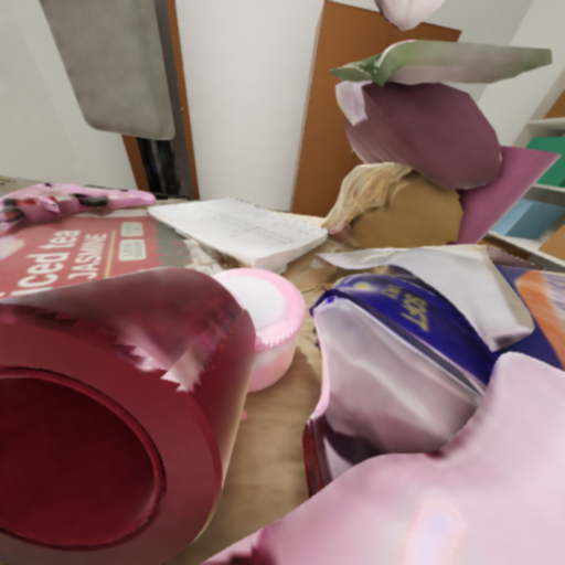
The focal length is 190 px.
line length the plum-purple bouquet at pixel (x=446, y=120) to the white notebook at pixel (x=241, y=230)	20.4 cm.
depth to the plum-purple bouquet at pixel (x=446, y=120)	14.9 cm.
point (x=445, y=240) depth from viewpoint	22.3 cm.
